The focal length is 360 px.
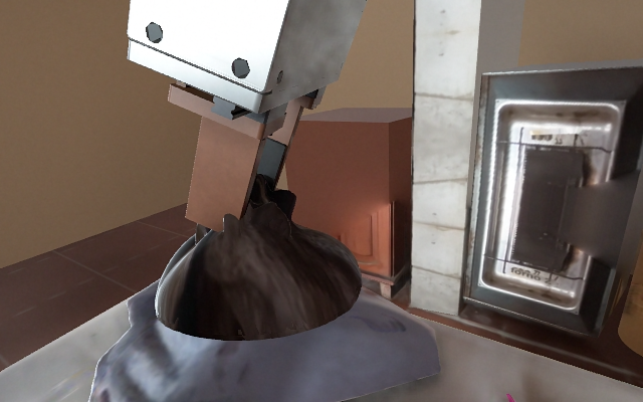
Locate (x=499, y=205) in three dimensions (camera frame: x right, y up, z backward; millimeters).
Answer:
(598, -15, -1195)

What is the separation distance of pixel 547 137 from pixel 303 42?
1.151 meters

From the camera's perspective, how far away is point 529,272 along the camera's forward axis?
47.47 inches

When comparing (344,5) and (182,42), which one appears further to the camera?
(344,5)

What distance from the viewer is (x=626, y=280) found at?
4.389 feet

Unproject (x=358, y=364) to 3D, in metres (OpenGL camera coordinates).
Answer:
(0.019, -0.086, -0.187)

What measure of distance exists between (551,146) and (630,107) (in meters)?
0.195

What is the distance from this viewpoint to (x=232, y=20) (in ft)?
0.310

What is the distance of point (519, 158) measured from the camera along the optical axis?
1.109 meters

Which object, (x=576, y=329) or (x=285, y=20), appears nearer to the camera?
(x=285, y=20)

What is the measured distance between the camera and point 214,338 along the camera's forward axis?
15.5 centimetres

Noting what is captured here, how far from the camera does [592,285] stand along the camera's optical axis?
110.7 centimetres

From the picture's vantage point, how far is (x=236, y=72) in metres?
0.100

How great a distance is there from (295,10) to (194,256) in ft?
0.390

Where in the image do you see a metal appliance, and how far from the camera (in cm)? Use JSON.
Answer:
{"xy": [571, 214], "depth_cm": 107.2}

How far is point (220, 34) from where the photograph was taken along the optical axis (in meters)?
0.097

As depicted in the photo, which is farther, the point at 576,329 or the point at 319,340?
the point at 576,329
